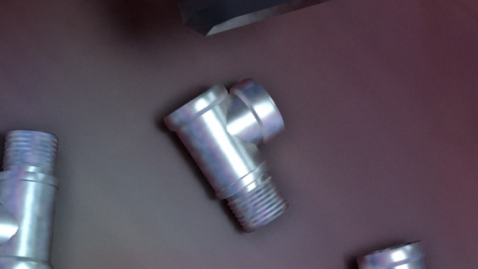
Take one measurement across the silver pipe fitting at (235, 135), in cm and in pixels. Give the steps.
Real span ≈ 5.3 cm
Endpoints: (204, 91), (287, 209)
Span in the image = √((287 - 204)² + (209 - 91)²) = 144 px
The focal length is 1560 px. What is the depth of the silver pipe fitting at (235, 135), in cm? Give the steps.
Depth = focal length × real span / span in the image = 1560 × 5.3 / 144 = 57.4 cm
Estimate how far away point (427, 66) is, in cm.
61.7
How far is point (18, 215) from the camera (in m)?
0.551
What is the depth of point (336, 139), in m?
0.604
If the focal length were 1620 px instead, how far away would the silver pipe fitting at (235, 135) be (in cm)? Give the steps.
Depth = focal length × real span / span in the image = 1620 × 5.3 / 144 = 59.6 cm
